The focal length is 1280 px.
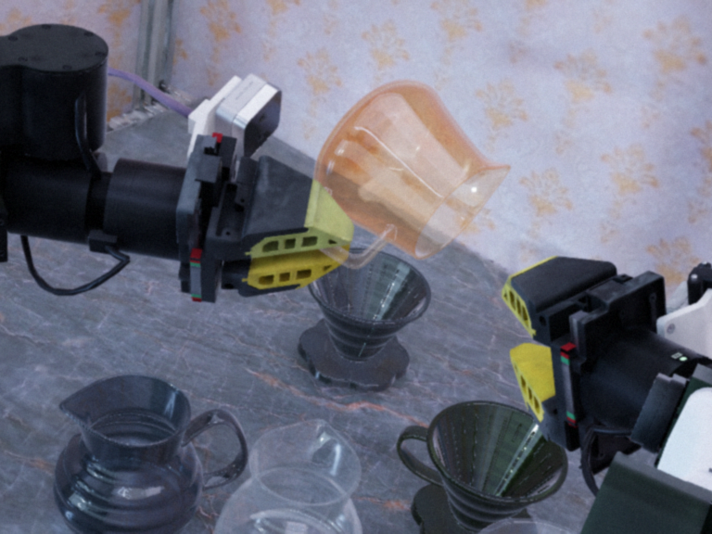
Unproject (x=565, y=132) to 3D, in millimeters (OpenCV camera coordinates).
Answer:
(194, -125, 1188)

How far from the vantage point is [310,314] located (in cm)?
116.3

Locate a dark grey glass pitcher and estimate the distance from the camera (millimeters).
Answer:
(129, 441), 967 millimeters

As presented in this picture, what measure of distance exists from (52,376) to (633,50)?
565 mm

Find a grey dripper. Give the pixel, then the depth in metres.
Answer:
(387, 284), 1.113 metres

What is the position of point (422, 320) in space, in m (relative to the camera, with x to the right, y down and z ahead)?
(0.061, 0.049, 1.187)

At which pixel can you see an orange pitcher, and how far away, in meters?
(367, 165), 0.769 meters

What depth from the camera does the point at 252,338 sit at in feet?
3.676

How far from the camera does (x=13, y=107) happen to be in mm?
712

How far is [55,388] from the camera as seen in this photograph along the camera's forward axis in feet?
3.363

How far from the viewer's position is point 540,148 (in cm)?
121.1

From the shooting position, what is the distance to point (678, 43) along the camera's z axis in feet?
3.563

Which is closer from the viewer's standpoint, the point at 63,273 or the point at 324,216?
the point at 324,216

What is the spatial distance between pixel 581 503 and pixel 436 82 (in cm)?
45.0

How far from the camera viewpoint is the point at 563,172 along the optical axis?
1.205 metres

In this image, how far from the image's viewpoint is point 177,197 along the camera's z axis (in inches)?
29.58

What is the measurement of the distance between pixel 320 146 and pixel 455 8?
0.799ft

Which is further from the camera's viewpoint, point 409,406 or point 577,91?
point 577,91

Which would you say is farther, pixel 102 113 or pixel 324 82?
pixel 324 82

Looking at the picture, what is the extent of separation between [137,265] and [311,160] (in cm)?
28.1
